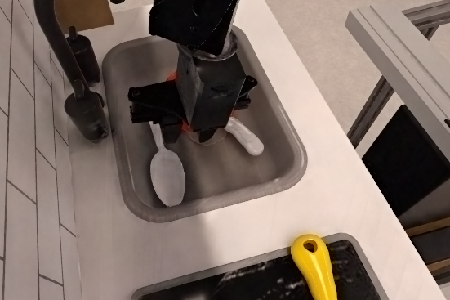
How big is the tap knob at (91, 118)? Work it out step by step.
Real size ≈ 5.0 cm
Edge pixels: (73, 92), (103, 136)
Size in the image = √((103 − 73)² + (136 − 92)²) = 53 px
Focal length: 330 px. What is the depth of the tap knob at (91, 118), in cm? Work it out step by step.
Depth = focal length × real size ÷ size in the image = 330 × 5.0 ÷ 53 = 31.1 cm
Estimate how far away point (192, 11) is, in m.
0.171
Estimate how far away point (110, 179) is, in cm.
31.7
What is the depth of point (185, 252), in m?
0.279
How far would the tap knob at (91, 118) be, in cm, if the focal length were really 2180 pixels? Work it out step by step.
Depth = focal length × real size ÷ size in the image = 2180 × 5.0 ÷ 53 = 205.7 cm
